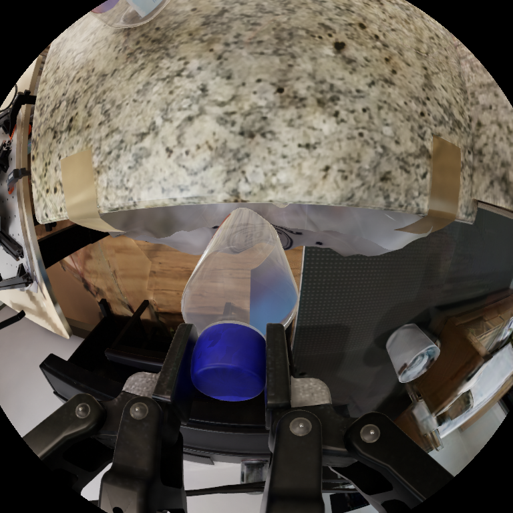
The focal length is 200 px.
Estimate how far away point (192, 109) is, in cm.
10.9
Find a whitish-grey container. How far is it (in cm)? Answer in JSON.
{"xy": [411, 353], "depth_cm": 102.4}
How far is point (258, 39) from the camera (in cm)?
8.6
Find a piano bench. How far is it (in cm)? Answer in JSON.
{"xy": [141, 359], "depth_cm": 74.7}
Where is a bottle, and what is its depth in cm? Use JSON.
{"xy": [242, 265], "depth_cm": 9.4}
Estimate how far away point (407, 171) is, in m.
0.119
